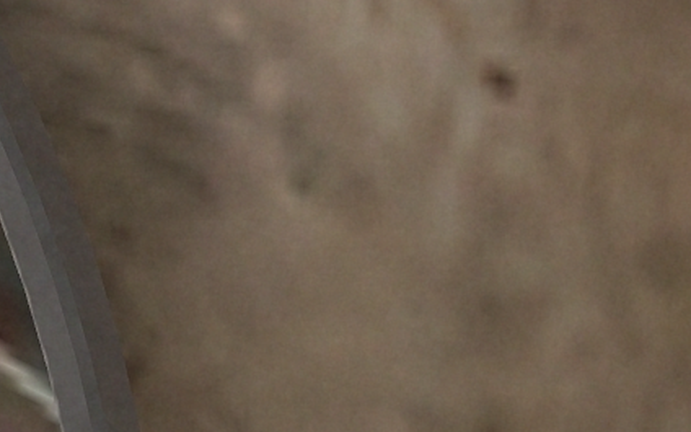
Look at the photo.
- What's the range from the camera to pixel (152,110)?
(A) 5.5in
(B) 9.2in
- B
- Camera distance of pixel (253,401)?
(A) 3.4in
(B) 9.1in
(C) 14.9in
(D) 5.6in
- B
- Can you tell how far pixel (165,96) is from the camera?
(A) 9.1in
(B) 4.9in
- A
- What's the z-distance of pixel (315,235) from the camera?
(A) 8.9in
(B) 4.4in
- A
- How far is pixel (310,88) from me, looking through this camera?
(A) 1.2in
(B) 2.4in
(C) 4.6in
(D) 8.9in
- D
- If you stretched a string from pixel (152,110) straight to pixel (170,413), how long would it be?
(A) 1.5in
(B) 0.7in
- A
